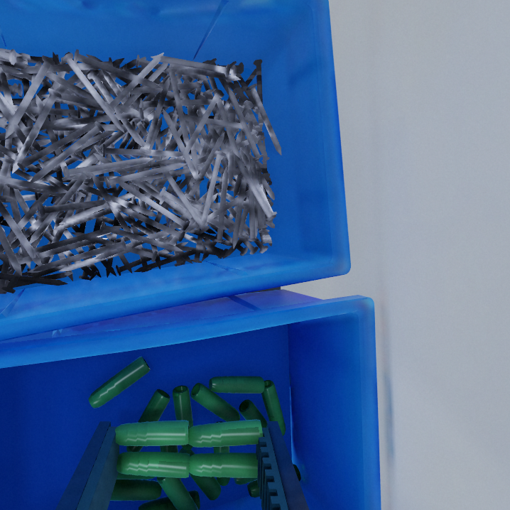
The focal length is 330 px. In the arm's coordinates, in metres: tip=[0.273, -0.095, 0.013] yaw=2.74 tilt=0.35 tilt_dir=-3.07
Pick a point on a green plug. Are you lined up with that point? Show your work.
Green plug: at (157, 404)
Where the gripper would land: (171, 405)
Gap right in the picture ~ -0.006 m
Gap up in the picture ~ 0.005 m
Picture right, in the arm's axes = (cos(yaw), sin(yaw)) = (cos(2.74), sin(2.74)) = (-0.920, 0.391)
Picture up, in the arm's axes = (-sin(yaw), cos(yaw)) = (-0.391, -0.920)
Move = gap right * picture right + gap up * picture up = -0.006 * (-0.920, 0.391) + 0.005 * (-0.391, -0.920) = (0.004, -0.007) m
Goal = tip + move = (0.273, -0.095) + (0.004, -0.007) = (0.277, -0.102) m
Distance to move = sqrt(0.004**2 + (-0.007)**2) = 0.008 m
Lined up (within 0.02 m)? 0.008 < 0.02, so yes
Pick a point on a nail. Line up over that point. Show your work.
Nail: at (54, 165)
Where the gripper would land: (171, 405)
Gap right in the picture ~ -0.043 m
Gap up in the picture ~ 0.094 m
Picture right, in the arm's axes = (cos(yaw), sin(yaw)) = (cos(2.74), sin(2.74)) = (-0.920, 0.391)
Picture up, in the arm's axes = (-sin(yaw), cos(yaw)) = (-0.391, -0.920)
Move = gap right * picture right + gap up * picture up = -0.043 * (-0.920, 0.391) + 0.094 * (-0.391, -0.920) = (0.003, -0.103) m
Goal = tip + move = (0.273, -0.095) + (0.003, -0.103) = (0.276, -0.198) m
Distance to move = sqrt(0.003**2 + (-0.103)**2) = 0.103 m
Lined up already (within 0.02 m)? 0.103 >= 0.02, so no
